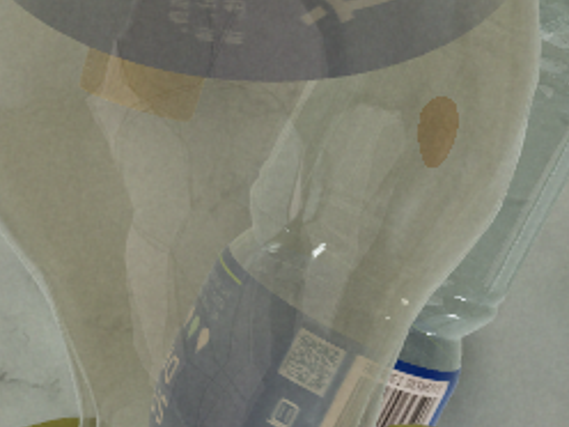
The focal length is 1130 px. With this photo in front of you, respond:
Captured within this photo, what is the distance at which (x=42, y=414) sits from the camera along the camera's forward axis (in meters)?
0.330

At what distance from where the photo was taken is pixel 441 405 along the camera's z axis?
255mm

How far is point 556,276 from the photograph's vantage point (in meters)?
0.282

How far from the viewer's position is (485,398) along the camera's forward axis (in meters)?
0.288

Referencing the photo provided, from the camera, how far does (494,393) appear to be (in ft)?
0.942

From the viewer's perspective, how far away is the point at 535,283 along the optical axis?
0.930 ft
